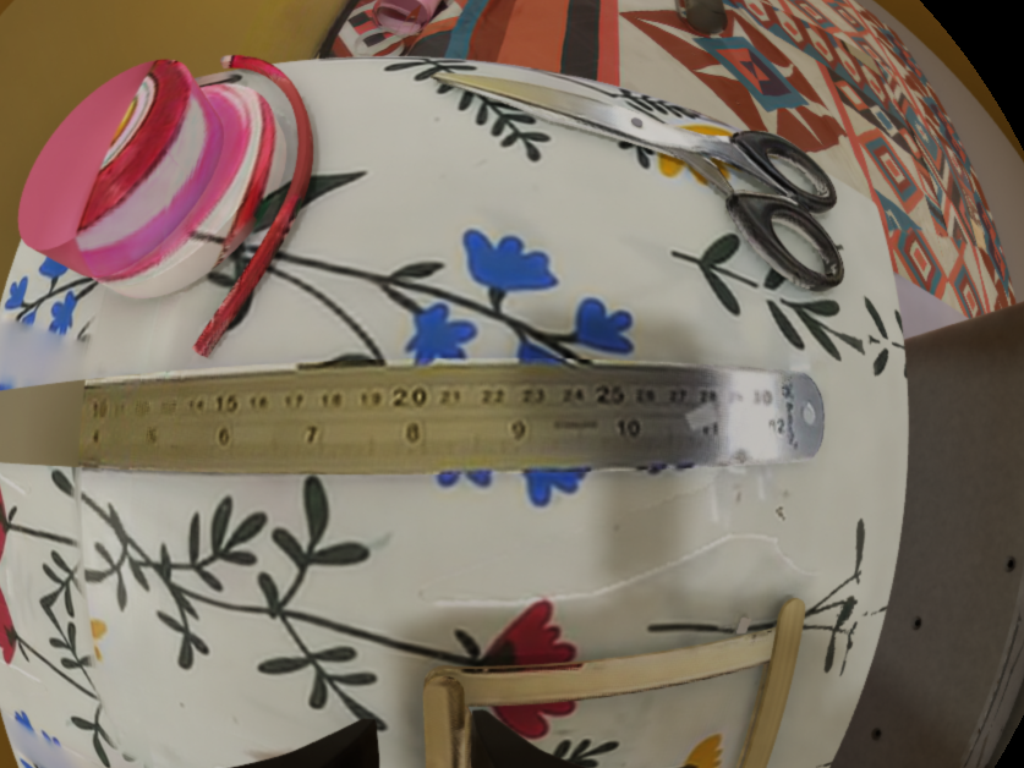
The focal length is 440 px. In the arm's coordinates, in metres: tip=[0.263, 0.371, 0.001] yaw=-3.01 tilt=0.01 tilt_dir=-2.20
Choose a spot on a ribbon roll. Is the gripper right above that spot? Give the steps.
Ribbon roll: at (191, 246)
Going straight down, the gripper lands at: (428, 695)
Error right in the picture ≈ -0.067 m
Error up in the picture ≈ 0.119 m
Picture right, in the arm's axes = (cos(yaw), sin(yaw)) = (cos(-3.01), sin(-3.01)) = (-0.991, -0.131)
Picture up, in the arm's axes = (-sin(yaw), cos(yaw)) = (0.131, -0.991)
Move = error right * picture right + error up * picture up = -0.067 * (-0.991, -0.131) + 0.119 * (0.131, -0.991) = (0.082, -0.109) m
New position = tip + move = (0.263, 0.371) + (0.082, -0.109) = (0.345, 0.262) m
Distance to move = sqrt(0.082^2 + (-0.109)^2) = 0.136 m
Lined up (within 0.02 m)? 0.136 >= 0.02, so no
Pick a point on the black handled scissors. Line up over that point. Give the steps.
Black handled scissors: at (630, 124)
Going straight down, the gripper lands at: (428, 695)
Error right in the picture ≈ 0.065 m
Error up in the picture ≈ 0.169 m
Picture right, in the arm's axes = (cos(yaw), sin(yaw)) = (cos(-3.01), sin(-3.01)) = (-0.991, -0.131)
Picture up, in the arm's axes = (-sin(yaw), cos(yaw)) = (0.131, -0.991)
Move = error right * picture right + error up * picture up = 0.065 * (-0.991, -0.131) + 0.169 * (0.131, -0.991) = (-0.042, -0.176) m
New position = tip + move = (0.263, 0.371) + (-0.042, -0.176) = (0.221, 0.195) m
Distance to move = sqrt((-0.042)^2 + (-0.176)^2) = 0.181 m
Lined up before moving (within 0.02 m)? 0.181 >= 0.02, so no
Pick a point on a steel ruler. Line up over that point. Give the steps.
Steel ruler: at (103, 413)
Going straight down, the gripper lands at: (428, 695)
Error right in the picture ≈ -0.103 m
Error up in the picture ≈ 0.073 m
Picture right, in the arm's axes = (cos(yaw), sin(yaw)) = (cos(-3.01), sin(-3.01)) = (-0.991, -0.131)
Picture up, in the arm's axes = (-sin(yaw), cos(yaw)) = (0.131, -0.991)
Move = error right * picture right + error up * picture up = -0.103 * (-0.991, -0.131) + 0.073 * (0.131, -0.991) = (0.112, -0.059) m
New position = tip + move = (0.263, 0.371) + (0.112, -0.059) = (0.375, 0.312) m
Distance to move = sqrt(0.112^2 + (-0.059)^2) = 0.127 m
Lined up before moving (within 0.02 m)? 0.127 >= 0.02, so no
